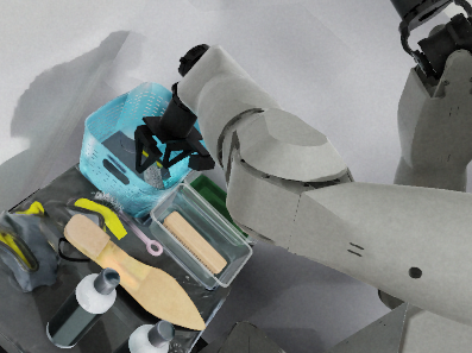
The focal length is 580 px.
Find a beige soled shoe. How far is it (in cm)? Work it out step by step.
Position in the image: (172, 301)
Edges: (64, 229), (200, 331)
Size in the image = sqrt((200 - 64)^2 + (331 - 229)^2) = 170 px
True size: about 26.9 cm
Distance from the camera = focal length * true size / size in the image = 580 * 26.9 / 170 = 91.8 cm
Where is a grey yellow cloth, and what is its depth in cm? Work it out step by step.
Position in the image: (36, 240)
Edges: (2, 212), (56, 275)
Size in the image = sqrt((56 - 2)^2 + (275 - 212)^2) = 83 px
True size: about 12.6 cm
Distance from the camera = focal length * true size / size in the image = 580 * 12.6 / 83 = 88.0 cm
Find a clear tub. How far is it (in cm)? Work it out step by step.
Position in the image: (222, 244)
Edges: (161, 200), (236, 274)
Size in the image = sqrt((236 - 161)^2 + (274 - 200)^2) = 105 px
True size: about 18.7 cm
Distance from the camera = focal length * true size / size in the image = 580 * 18.7 / 105 = 103.3 cm
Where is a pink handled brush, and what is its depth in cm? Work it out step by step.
Position in the image: (123, 216)
Edges: (97, 191), (161, 252)
Size in the image = sqrt((161 - 97)^2 + (252 - 191)^2) = 88 px
True size: about 15.5 cm
Distance from the camera = focal length * true size / size in the image = 580 * 15.5 / 88 = 102.2 cm
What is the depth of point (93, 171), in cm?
102.2
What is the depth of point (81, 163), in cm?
103.2
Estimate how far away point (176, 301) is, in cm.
92.7
